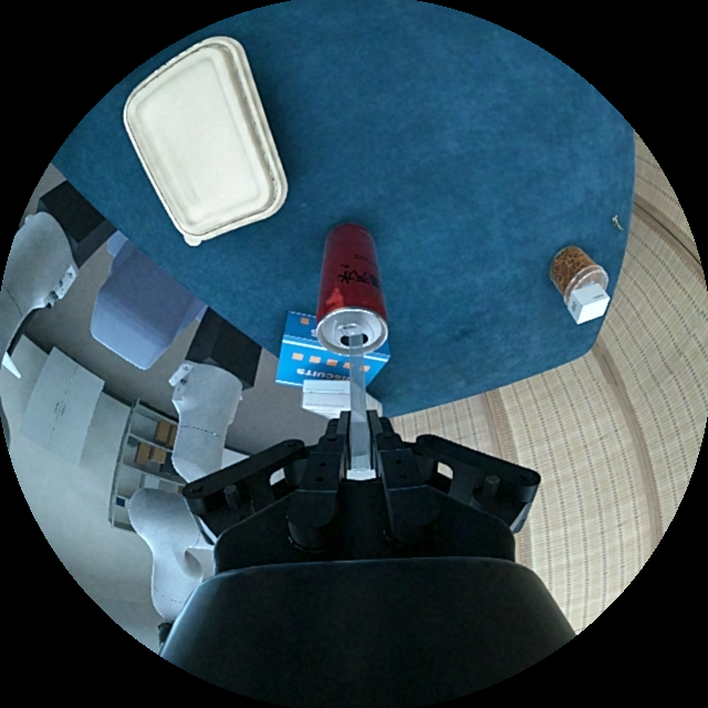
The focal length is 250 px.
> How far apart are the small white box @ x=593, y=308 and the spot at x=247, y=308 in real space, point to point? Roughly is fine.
Roughly 51 cm
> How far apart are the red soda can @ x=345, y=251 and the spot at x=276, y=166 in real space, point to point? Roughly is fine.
Roughly 10 cm
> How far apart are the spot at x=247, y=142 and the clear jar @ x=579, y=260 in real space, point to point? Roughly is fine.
Roughly 41 cm
